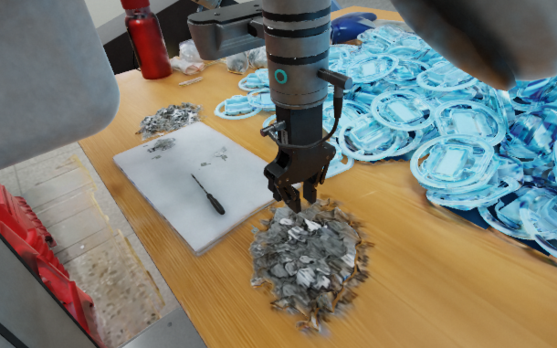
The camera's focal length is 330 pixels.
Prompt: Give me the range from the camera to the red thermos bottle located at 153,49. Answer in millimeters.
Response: ~895 mm

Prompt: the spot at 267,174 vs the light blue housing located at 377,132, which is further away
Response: the light blue housing located at 377,132

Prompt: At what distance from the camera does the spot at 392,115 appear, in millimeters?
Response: ~573 mm

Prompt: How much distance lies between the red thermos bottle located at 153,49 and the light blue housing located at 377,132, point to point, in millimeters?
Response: ~657 mm

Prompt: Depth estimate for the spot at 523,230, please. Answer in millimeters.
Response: ~389 mm

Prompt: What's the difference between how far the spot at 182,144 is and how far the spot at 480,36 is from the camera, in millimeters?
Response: ~563 mm

